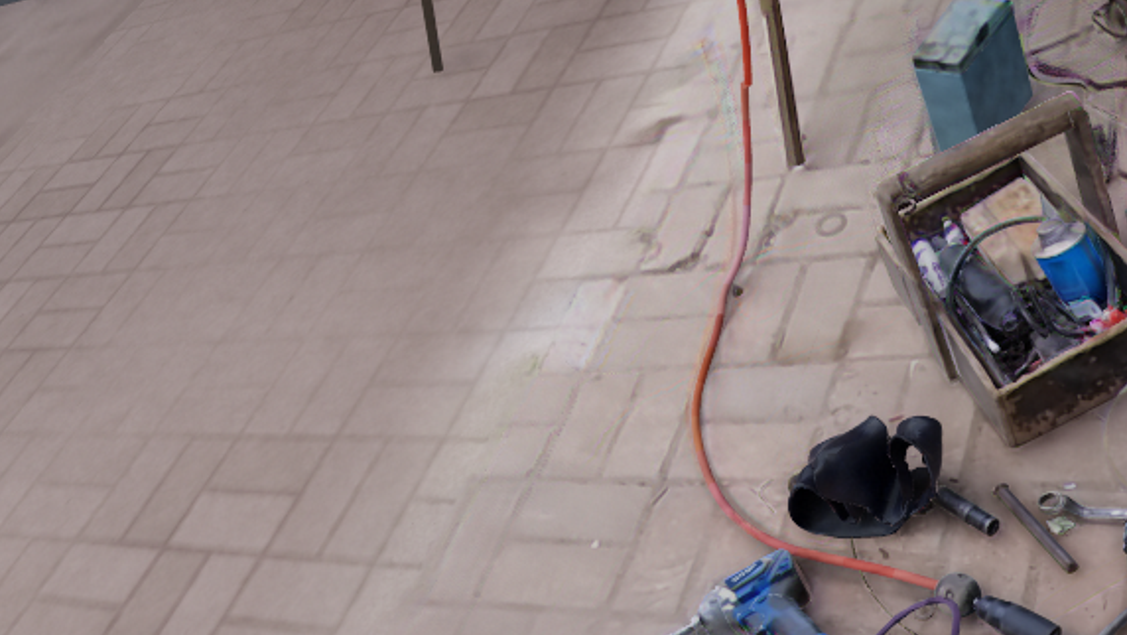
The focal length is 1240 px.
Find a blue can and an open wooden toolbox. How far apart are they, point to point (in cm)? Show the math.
Blue can: at (1078, 263), depth ≈ 141.1 cm
Open wooden toolbox: at (1039, 411), depth ≈ 138.6 cm
Offset across the image ≈ 17.6 cm
Depth offset = 141.1 - 138.6 = 2.5 cm
Total distance = sqrt(offset across the image^2 + depth offset^2) = sqrt(17.6^2 + 2.5^2) = 17.8 cm
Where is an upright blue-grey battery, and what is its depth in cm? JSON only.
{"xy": [956, 91], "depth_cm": 169.7}
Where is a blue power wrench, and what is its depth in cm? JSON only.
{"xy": [765, 588], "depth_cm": 134.4}
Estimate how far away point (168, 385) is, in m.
2.23
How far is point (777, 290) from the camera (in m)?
1.76
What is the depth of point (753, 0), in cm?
233.8
